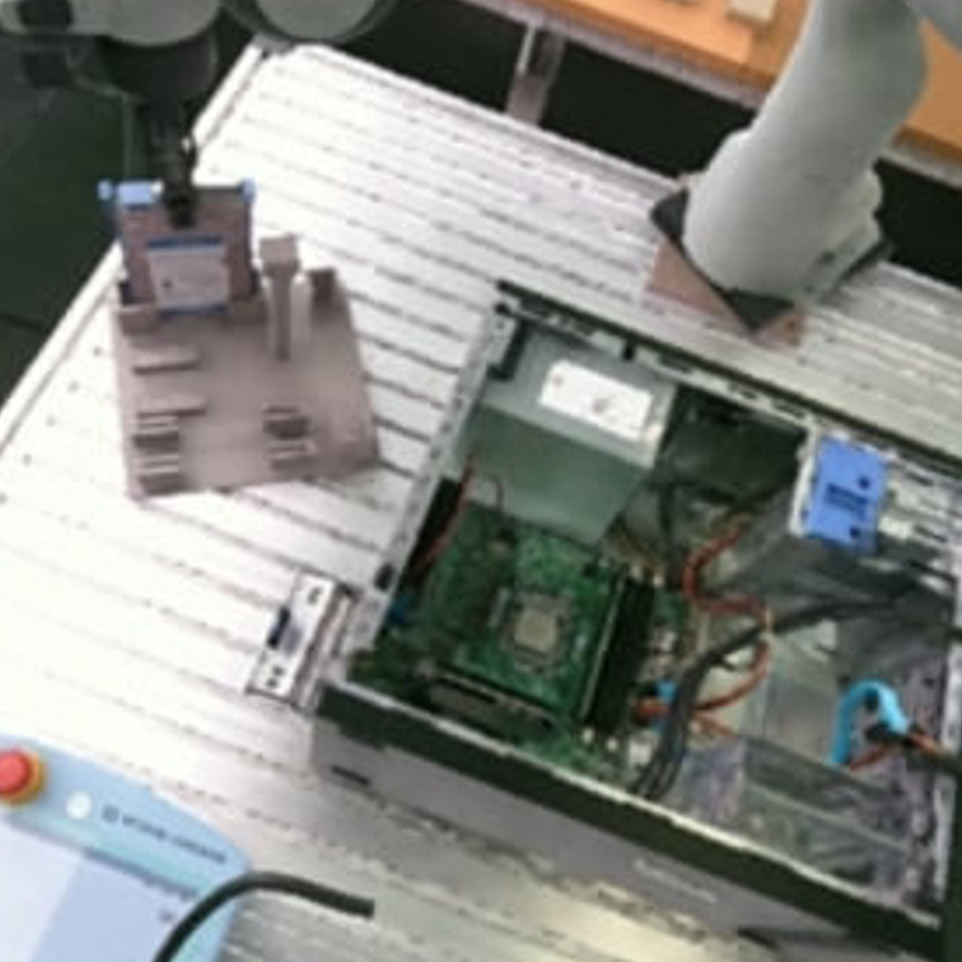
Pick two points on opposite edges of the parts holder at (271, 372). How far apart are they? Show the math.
Physical span ~ 22.1 cm
Edges: (116, 378), (360, 348)
Apparent span = sqrt((360 - 116)**2 + (378 - 348)**2) = 246 px
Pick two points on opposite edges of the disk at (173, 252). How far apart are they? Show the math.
Physical span ~ 10.4 cm
Edges: (122, 254), (251, 250)
Apparent span = sqrt((251 - 122)**2 + (254 - 250)**2) = 129 px
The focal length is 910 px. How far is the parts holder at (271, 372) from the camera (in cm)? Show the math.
Depth = focal length * physical span / apparent span = 910 * 22.1 / 246 = 81.8 cm
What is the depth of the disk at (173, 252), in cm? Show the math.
Depth = focal length * physical span / apparent span = 910 * 10.4 / 129 = 73.4 cm
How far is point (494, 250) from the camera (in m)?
0.95
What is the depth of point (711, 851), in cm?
55.0
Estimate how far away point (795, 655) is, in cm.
78.8
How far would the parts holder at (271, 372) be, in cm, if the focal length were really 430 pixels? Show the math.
Depth = focal length * physical span / apparent span = 430 * 22.1 / 246 = 38.6 cm
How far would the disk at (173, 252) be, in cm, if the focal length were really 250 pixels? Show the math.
Depth = focal length * physical span / apparent span = 250 * 10.4 / 129 = 20.2 cm
